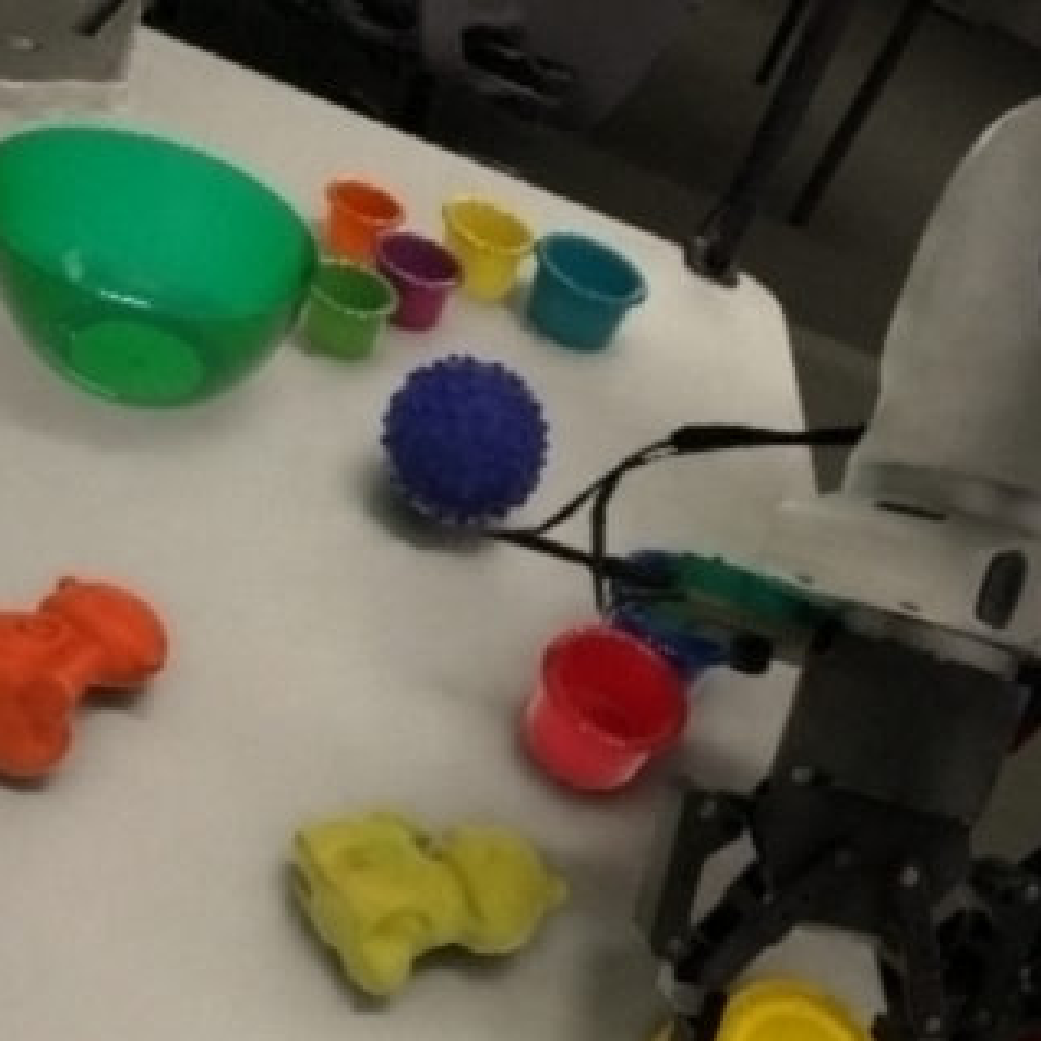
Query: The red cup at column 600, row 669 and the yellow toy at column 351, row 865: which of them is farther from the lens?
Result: The red cup
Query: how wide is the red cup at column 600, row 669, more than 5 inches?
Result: No
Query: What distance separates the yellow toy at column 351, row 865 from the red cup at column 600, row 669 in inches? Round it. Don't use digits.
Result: Seven inches
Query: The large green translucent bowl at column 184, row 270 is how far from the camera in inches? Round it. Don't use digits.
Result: Twenty-three inches
